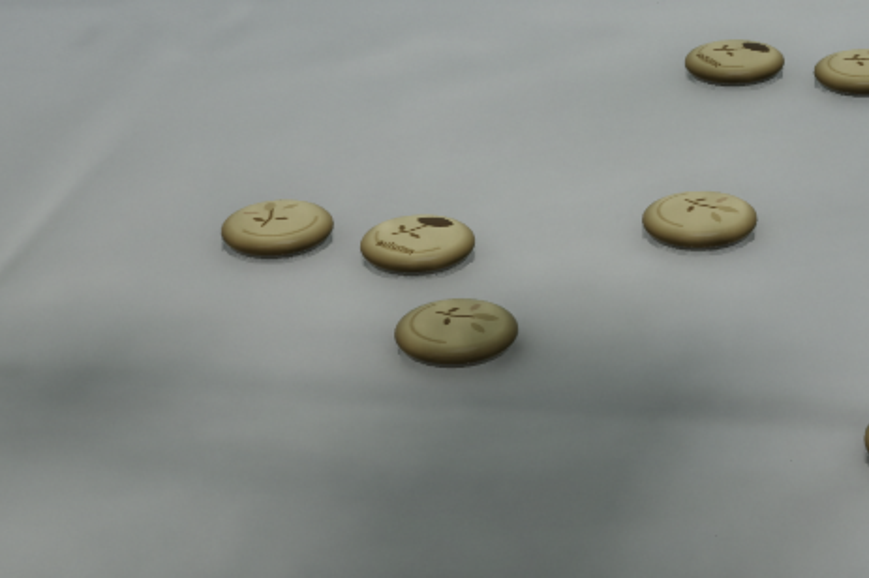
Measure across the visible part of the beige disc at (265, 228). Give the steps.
Physical span ≈ 2.5 cm
Edge pixels: (221, 228), (332, 228)
Span in pixels = 332 − 221 = 111 px
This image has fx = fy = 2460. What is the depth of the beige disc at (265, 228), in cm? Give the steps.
Depth = focal length × physical span / span in pixels = 2460 × 2.5 / 111 = 55.4 cm
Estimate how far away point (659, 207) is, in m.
0.540
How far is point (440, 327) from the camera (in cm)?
49.3
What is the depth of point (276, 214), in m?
0.546
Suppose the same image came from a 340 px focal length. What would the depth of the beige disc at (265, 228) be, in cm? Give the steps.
Depth = focal length × physical span / span in pixels = 340 × 2.5 / 111 = 7.7 cm
